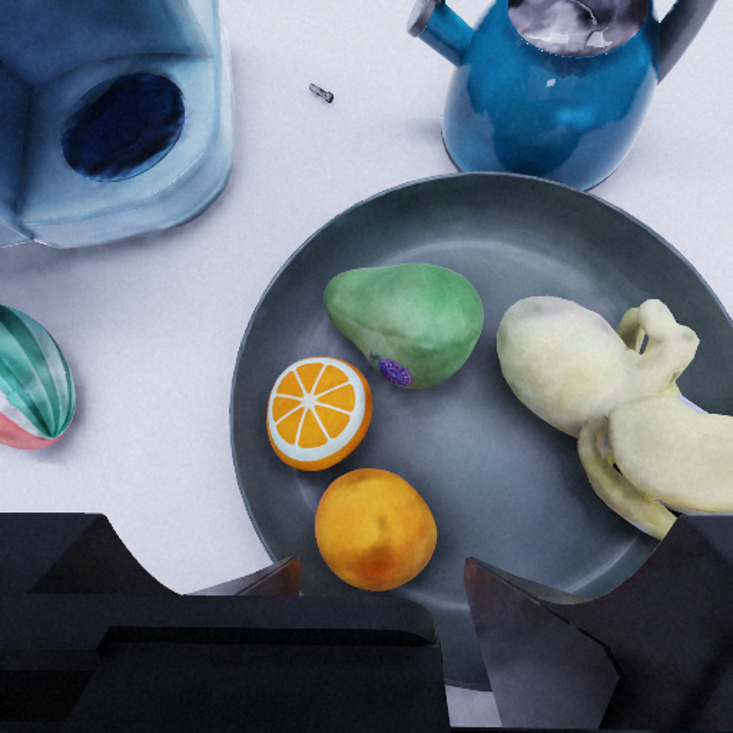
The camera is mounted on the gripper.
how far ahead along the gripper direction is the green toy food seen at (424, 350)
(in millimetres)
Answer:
63 millimetres.
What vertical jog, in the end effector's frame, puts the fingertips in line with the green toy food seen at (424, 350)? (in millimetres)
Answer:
Up 61 millimetres.
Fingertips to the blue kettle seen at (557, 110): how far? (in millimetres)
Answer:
232 millimetres.
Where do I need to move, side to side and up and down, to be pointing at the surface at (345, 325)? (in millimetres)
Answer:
Left 19 millimetres and up 62 millimetres.
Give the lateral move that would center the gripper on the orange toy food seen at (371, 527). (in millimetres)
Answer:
Left 4 millimetres.
